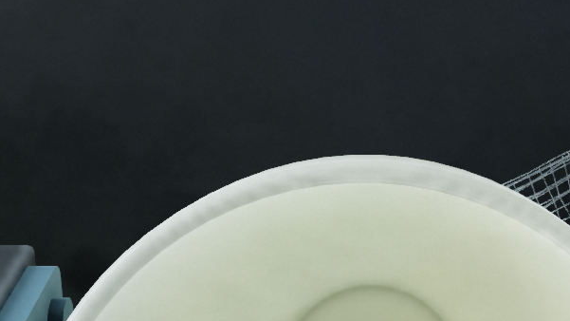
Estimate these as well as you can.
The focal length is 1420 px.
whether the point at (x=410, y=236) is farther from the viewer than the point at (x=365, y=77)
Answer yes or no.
No
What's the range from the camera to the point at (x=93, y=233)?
40.9 cm
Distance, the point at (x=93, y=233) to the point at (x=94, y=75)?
4.5 cm
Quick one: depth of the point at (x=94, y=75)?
40.8 cm
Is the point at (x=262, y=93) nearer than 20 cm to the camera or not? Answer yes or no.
No
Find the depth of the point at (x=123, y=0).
40.6 cm
